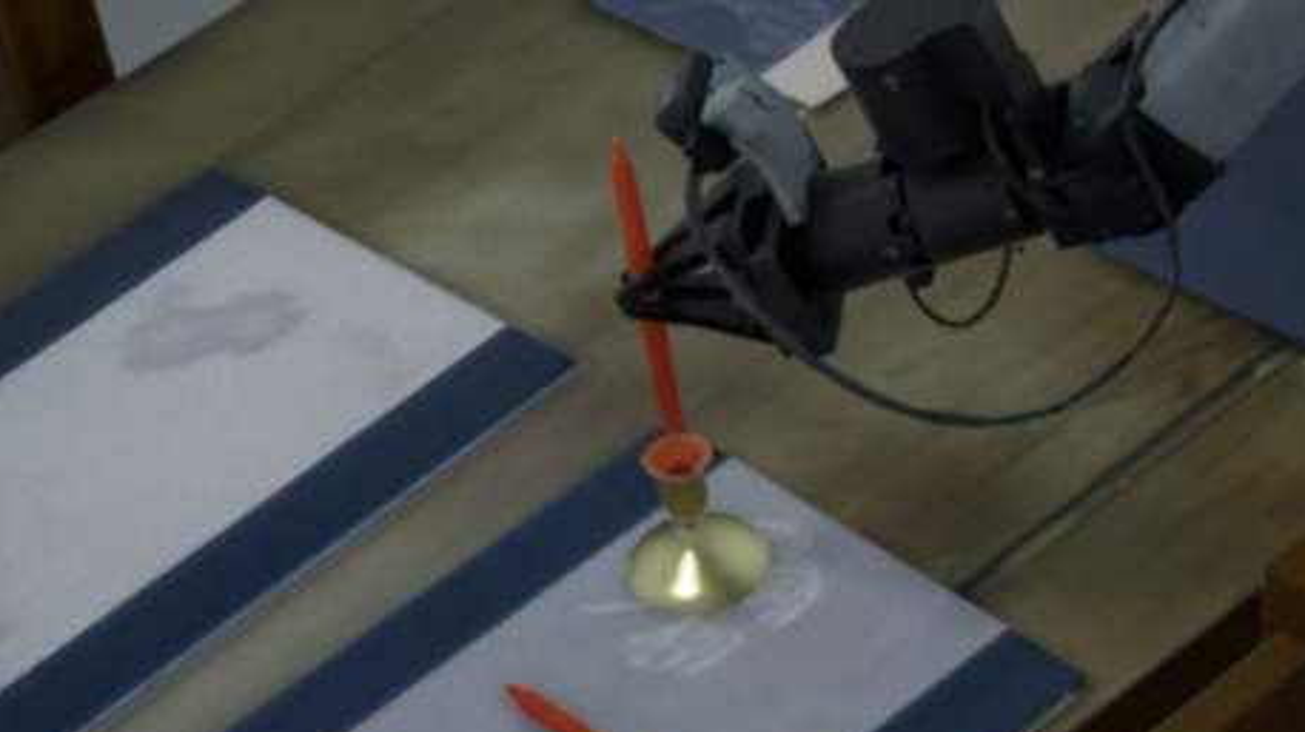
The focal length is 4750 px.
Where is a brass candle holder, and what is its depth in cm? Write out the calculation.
Pixel: (716, 576)
Edges: (698, 436), (698, 612)
Size in pixels = 612 - 436 = 176 px
Real size ≈ 8.6 cm
Depth = focal length · real size / size in pixels = 4750 · 8.6 / 176 = 232.1 cm
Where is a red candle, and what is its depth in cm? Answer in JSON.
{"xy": [633, 237], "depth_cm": 219.9}
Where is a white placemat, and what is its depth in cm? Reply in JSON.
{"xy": [104, 437], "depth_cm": 248.7}
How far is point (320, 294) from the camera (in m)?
2.553
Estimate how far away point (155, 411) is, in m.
2.497
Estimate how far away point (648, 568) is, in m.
2.322
